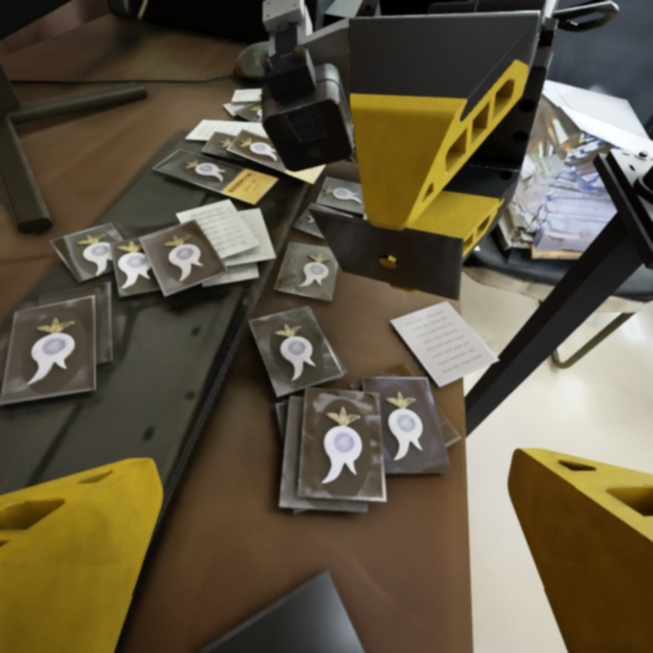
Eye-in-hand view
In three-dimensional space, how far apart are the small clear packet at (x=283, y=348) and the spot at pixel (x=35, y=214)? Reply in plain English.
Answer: Straight line: 217mm.
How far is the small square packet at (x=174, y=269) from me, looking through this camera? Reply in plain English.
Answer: Estimated at 232mm.
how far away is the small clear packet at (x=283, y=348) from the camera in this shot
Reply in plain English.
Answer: I'd estimate 227mm.
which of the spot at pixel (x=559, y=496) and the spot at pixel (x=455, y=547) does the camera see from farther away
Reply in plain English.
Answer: The spot at pixel (x=455, y=547) is the farther one.
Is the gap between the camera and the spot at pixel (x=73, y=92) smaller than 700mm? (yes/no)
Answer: Yes
